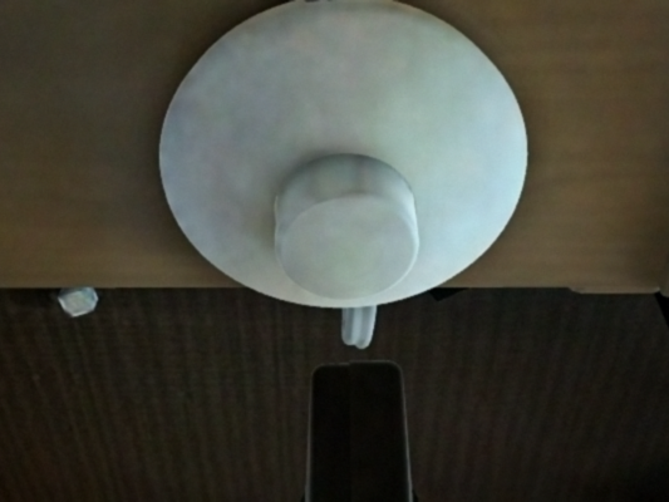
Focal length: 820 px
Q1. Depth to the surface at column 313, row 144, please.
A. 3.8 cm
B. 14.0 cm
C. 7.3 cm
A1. B

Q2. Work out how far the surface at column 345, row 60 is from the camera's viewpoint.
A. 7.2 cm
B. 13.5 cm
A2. B

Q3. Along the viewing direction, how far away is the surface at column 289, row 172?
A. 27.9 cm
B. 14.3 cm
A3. B

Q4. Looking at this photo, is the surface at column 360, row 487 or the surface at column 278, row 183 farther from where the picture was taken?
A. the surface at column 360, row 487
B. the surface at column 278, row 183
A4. B

